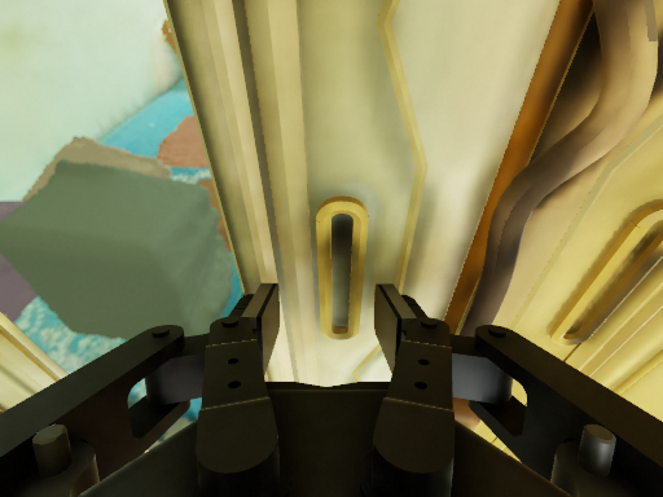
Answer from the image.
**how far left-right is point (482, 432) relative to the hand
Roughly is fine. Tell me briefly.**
Around 5 inches to the right.

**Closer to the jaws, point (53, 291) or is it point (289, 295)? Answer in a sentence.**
The closer one is point (289, 295).

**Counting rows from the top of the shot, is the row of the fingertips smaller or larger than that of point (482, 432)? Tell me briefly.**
The row number is smaller for the fingertips.

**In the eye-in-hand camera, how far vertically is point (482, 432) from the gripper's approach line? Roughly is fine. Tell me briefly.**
Roughly 5 inches down.

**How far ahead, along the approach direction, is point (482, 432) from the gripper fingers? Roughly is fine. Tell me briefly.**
4 inches along the approach axis.

